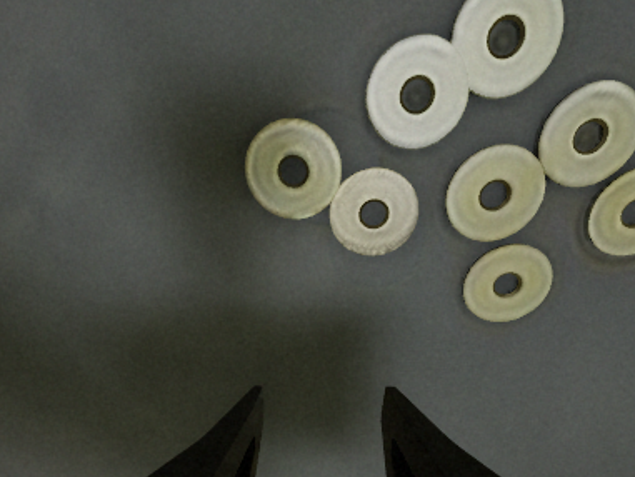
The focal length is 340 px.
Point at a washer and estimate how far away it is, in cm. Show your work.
Position in the image: (344, 202)
Edge pixels: (330, 211), (417, 211)
Apparent size = 417 - 330 = 87 px
Real size ≈ 3.0 cm
Distance from the camera = focal length × real size / apparent size = 340 × 3.0 / 87 = 11.7 cm
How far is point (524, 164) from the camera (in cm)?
10.9
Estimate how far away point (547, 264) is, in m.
0.123
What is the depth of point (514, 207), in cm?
11.5
